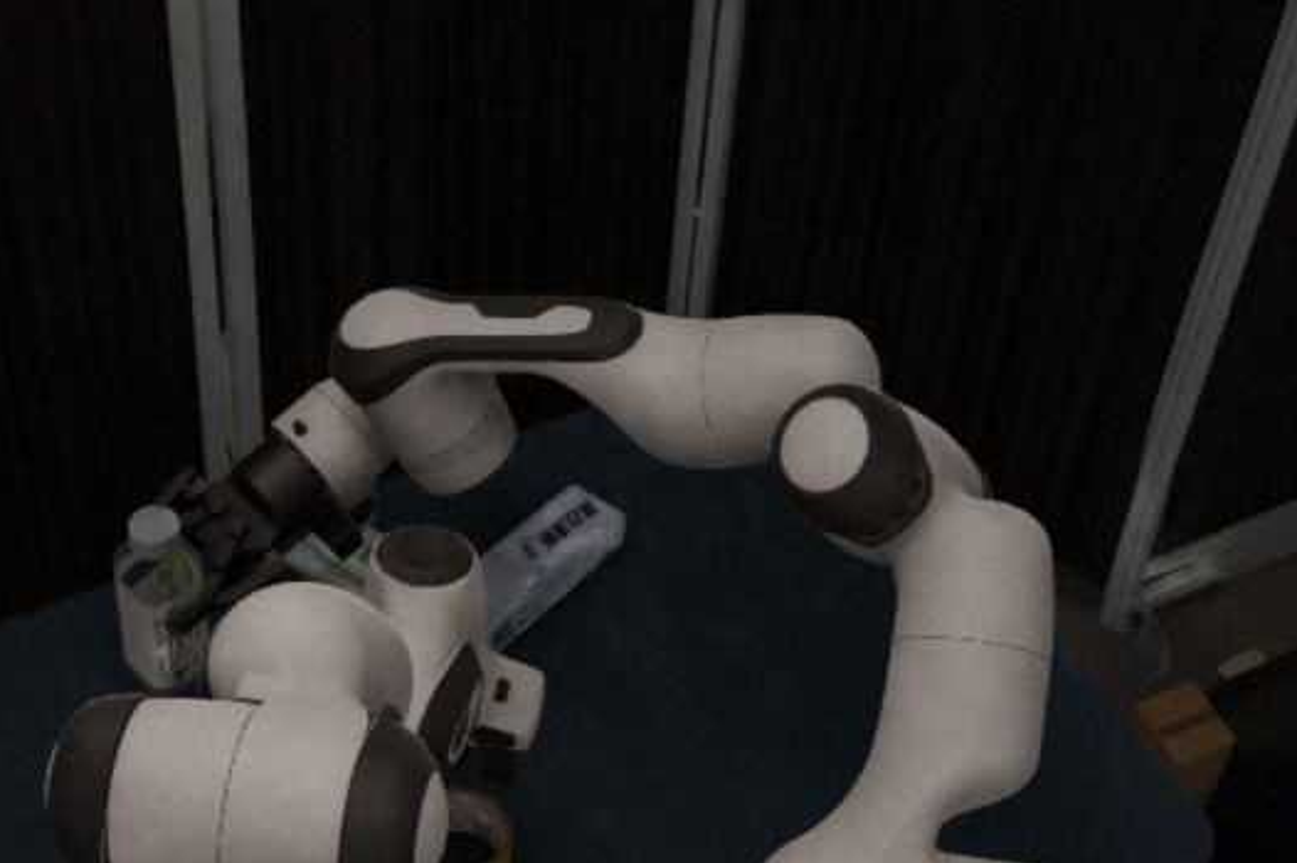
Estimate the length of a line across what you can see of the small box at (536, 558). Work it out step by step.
True size ~ 7.4 cm
Opposite edges: (513, 532), (566, 593)
Apparent size = sqrt((566 - 513)**2 + (593 - 532)**2) = 81 px
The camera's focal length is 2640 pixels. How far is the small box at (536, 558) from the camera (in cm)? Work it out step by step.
Depth = focal length * true size / apparent size = 2640 * 7.4 / 81 = 241.2 cm
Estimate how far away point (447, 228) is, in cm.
283.1
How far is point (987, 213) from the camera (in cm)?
293.8
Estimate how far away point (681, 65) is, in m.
2.88
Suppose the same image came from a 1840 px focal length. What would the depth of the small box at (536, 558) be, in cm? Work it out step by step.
Depth = focal length * true size / apparent size = 1840 * 7.4 / 81 = 168.1 cm
